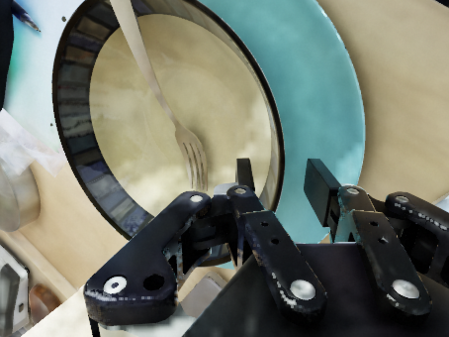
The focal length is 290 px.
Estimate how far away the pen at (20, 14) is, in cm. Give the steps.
Actual size ≈ 3.6 cm
Opposite edges: (11, 5), (37, 30)
Size in pixels = √((37 - 11)² + (30 - 5)²) = 36 px
Depth = focal length × actual size / size in pixels = 290 × 3.6 / 36 = 29.0 cm
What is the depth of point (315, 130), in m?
0.209
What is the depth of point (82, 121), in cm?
25.6
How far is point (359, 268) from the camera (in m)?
0.087
